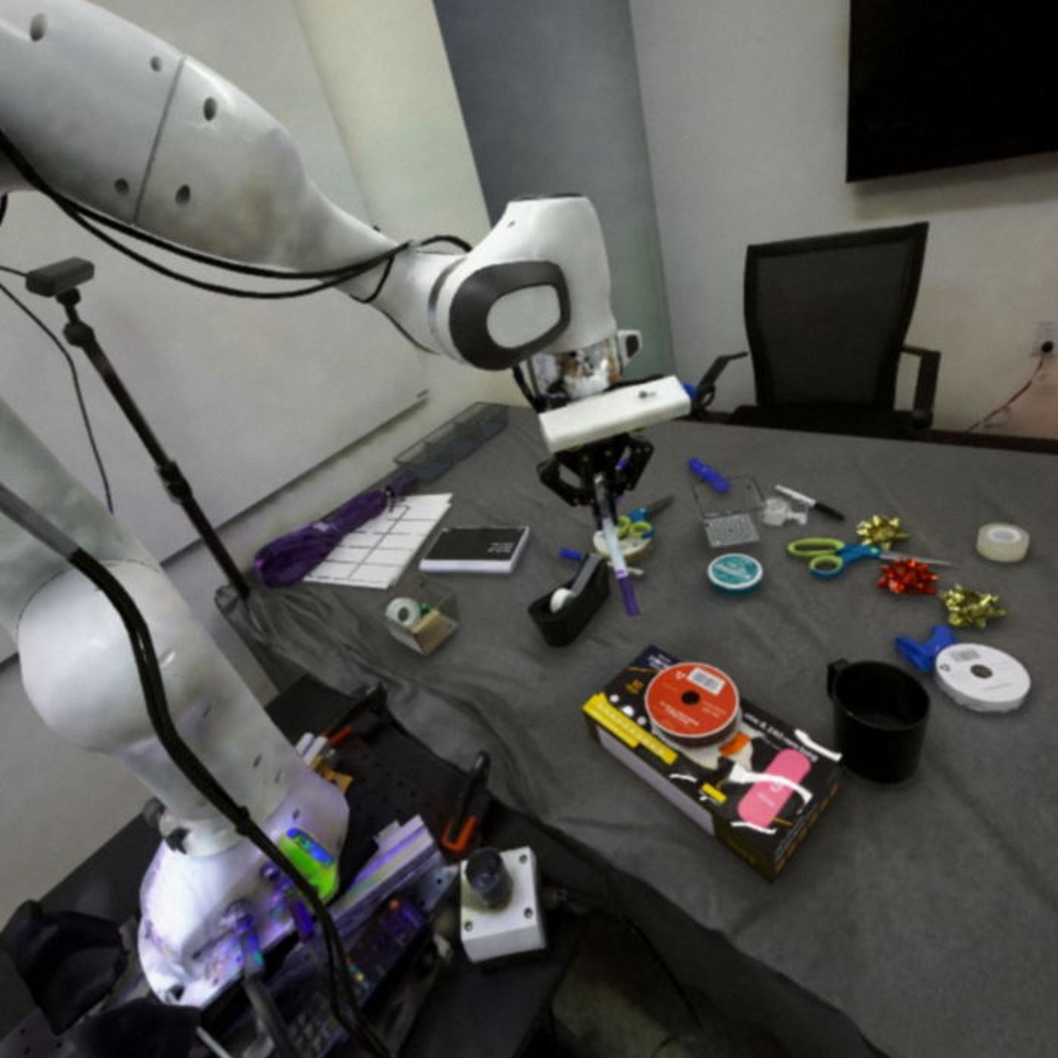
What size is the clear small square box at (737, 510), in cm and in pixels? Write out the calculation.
True size: about 10.6 cm
Edge pixels: (700, 517), (767, 506)
Size in pixels = sqrt((767 - 700)^2 + (517 - 506)^2) = 68 px
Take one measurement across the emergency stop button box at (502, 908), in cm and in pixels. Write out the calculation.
True size: about 9.0 cm
Edge pixels: (461, 908), (554, 908)
Size in pixels = 554 - 461 = 93 px
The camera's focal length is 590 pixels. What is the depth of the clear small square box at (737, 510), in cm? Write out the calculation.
Depth = focal length * true size / size in pixels = 590 * 10.6 / 68 = 92.0 cm
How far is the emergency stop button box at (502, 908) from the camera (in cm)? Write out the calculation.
Depth = focal length * true size / size in pixels = 590 * 9.0 / 93 = 57.1 cm
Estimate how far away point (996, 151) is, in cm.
156.9
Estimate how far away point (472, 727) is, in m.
0.787
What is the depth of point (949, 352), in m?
1.988
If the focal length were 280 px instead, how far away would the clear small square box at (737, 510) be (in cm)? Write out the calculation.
Depth = focal length * true size / size in pixels = 280 * 10.6 / 68 = 43.6 cm
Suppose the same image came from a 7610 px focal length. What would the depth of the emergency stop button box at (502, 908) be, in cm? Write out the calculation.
Depth = focal length * true size / size in pixels = 7610 * 9.0 / 93 = 736.5 cm
